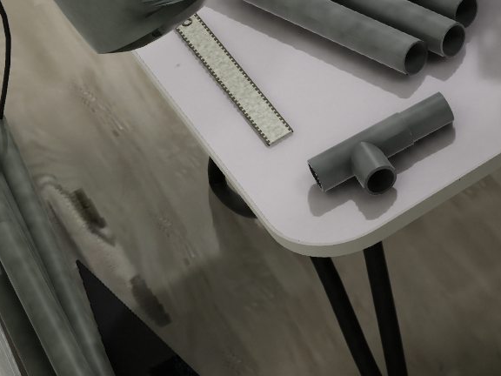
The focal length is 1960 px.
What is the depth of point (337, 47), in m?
1.468
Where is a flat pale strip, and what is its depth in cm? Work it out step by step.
Location: (205, 43)
Edge pixels: (223, 89), (245, 71)
Span in pixels = sqrt((245 - 223)**2 + (89 - 71)**2) = 28 px
True span ~ 2.2 cm
Depth = focal length * true span / span in pixels = 1960 * 2.2 / 28 = 154.0 cm
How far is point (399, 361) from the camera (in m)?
1.488
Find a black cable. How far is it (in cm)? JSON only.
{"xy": [7, 53], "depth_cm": 181.0}
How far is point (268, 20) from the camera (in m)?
1.511
